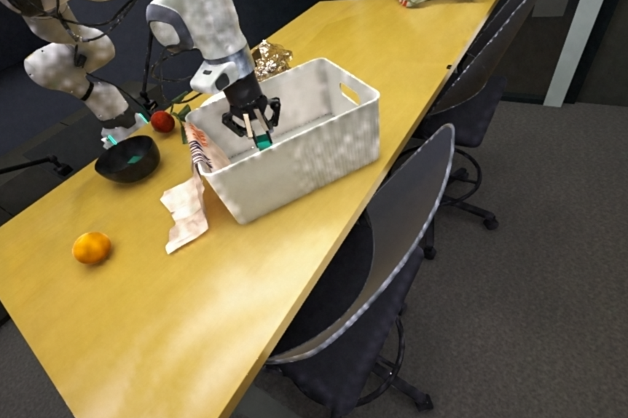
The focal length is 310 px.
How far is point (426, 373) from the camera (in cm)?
126.4
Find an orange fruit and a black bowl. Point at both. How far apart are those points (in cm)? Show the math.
Orange fruit: at (99, 246), depth ≈ 66.8 cm
Black bowl: at (117, 166), depth ≈ 93.2 cm
Gap across the image ≈ 23.5 cm
Depth gap = 93.2 - 66.8 = 26.4 cm
Distance = sqrt(gap across the image^2 + depth gap^2) = sqrt(23.5^2 + 26.4^2) = 35.3 cm
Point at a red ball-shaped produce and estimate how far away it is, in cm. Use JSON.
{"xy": [159, 120], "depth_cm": 98.9}
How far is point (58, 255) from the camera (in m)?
0.74
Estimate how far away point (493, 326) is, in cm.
132.7
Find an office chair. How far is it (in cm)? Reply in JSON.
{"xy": [335, 363], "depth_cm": 70.6}
